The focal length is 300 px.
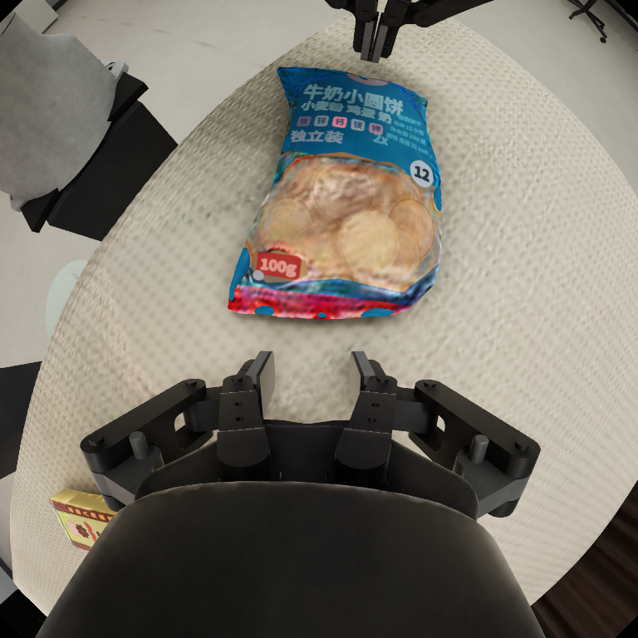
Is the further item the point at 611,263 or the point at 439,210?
the point at 611,263

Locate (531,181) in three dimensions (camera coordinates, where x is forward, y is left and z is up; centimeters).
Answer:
(18.0, -17.0, 11.0)

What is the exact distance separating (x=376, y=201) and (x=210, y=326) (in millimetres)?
126

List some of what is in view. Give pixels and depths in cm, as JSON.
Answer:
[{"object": "blue snack bag", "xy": [365, 256], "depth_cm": 14.3}]

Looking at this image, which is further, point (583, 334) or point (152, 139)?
point (152, 139)

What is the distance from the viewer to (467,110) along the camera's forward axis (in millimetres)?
180

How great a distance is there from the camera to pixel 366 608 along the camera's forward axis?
1.5cm

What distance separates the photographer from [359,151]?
0.14m

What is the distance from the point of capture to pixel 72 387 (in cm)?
18.8

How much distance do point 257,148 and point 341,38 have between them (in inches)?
5.49

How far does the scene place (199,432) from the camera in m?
0.11

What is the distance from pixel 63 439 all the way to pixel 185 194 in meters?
0.24

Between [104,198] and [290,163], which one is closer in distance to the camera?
[290,163]

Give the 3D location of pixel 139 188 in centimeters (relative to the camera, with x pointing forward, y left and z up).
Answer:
(26.9, 19.9, 14.5)

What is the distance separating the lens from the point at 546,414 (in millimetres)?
184

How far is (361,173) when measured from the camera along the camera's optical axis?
14.1 centimetres

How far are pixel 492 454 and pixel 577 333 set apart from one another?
0.654 feet

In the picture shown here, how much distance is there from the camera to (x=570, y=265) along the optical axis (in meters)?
0.18
